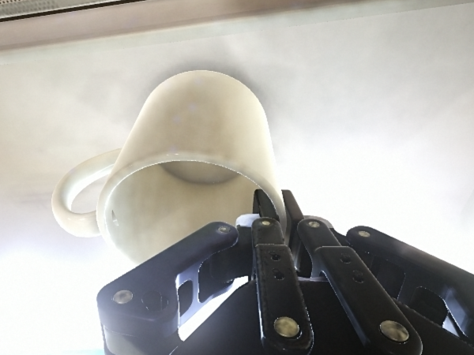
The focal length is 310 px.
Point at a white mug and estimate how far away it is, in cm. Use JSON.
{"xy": [154, 190], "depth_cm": 21.0}
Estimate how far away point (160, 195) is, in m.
0.21
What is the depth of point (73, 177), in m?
0.18
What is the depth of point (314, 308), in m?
0.09
